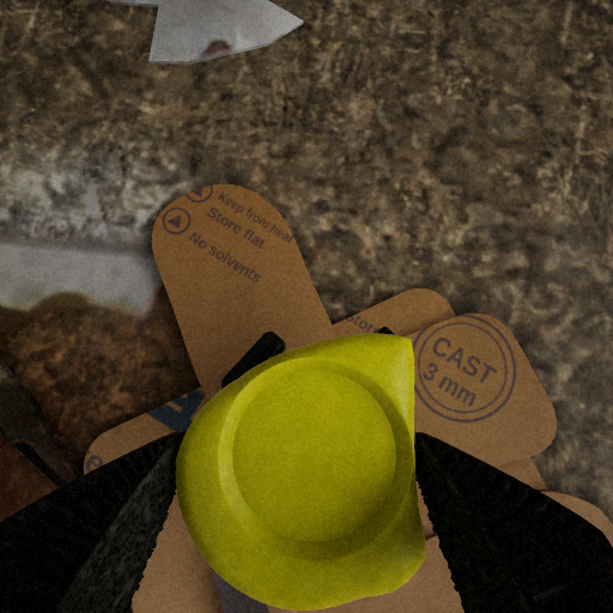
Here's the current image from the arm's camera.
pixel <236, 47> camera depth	21.0 cm.
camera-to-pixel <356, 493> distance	10.3 cm.
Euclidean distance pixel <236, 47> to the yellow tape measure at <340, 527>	24.5 cm.
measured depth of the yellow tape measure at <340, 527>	10.2 cm.
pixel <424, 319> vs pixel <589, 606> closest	Pixel <589, 606>.
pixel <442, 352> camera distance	18.1 cm.
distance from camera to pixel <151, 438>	17.7 cm.
